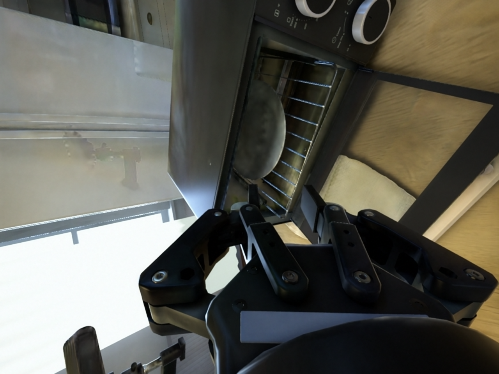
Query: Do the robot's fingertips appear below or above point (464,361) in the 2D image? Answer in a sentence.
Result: In the 2D image, the robot's fingertips are above point (464,361).
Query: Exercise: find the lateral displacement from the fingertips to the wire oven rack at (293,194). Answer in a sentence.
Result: Seen from the wrist camera, the wire oven rack at (293,194) is offset from the fingertips by 5.1 cm right.
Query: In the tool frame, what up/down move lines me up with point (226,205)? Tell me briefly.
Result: Move the gripper 10.2 cm down.
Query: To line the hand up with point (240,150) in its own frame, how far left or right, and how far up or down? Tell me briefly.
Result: Shift 3.6 cm left and 2.8 cm down.
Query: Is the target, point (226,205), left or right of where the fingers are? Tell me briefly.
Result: Relative to the gripper, point (226,205) is on the left.
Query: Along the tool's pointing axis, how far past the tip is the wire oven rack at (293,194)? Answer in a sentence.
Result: The forward offset of the wire oven rack at (293,194) from the gripper's fingertips along the gripper's pointing direction is 14.6 cm.
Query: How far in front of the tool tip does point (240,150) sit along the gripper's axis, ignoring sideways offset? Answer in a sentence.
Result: Along the gripper's pointing direction, point (240,150) lies ahead of the fingertips by 26.2 cm.
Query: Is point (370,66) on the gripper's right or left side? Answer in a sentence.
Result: In the photo, point (370,66) is found to the right of the gripper.
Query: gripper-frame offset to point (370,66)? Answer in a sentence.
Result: Move the gripper 15.7 cm right, 11.4 cm up and 18.7 cm forward.
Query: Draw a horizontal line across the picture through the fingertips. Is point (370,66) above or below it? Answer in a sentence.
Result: In the picture, point (370,66) is above the fingertips.
